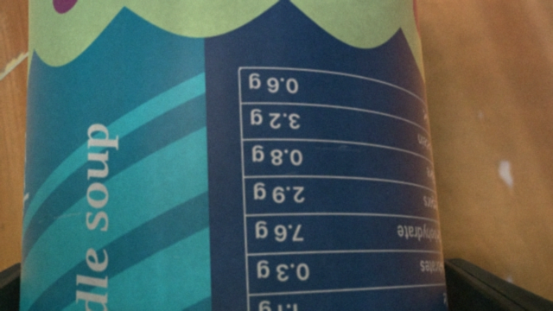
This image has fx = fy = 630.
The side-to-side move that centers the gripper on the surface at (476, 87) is 2.4 inches right.
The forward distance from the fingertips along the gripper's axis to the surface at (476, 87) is 1.5 inches.
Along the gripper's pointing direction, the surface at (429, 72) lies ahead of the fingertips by 1.8 inches.
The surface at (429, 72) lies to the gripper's right.
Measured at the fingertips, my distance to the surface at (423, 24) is 3.1 inches.
